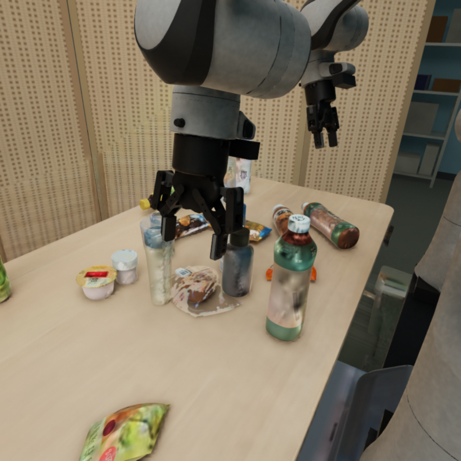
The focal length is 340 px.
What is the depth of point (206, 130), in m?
0.41
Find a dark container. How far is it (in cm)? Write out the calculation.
Location: (232, 261)
Opposite edges: (222, 269), (252, 271)
Apparent span = sqrt((252 - 222)^2 + (271 - 269)^2) = 30 px
Real span: about 5.9 cm
Distance from the camera = focal length * real span / apparent span = 340 * 5.9 / 30 = 66.9 cm
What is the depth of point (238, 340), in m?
0.58
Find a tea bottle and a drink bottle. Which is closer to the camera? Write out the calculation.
Tea bottle: pixel (342, 234), depth: about 84.7 cm
Drink bottle: pixel (284, 294), depth: about 53.9 cm
Depths: 53.9 < 84.7
Closer: drink bottle
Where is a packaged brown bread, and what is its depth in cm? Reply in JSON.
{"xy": [203, 291], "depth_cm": 64.2}
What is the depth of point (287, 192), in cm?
124.0
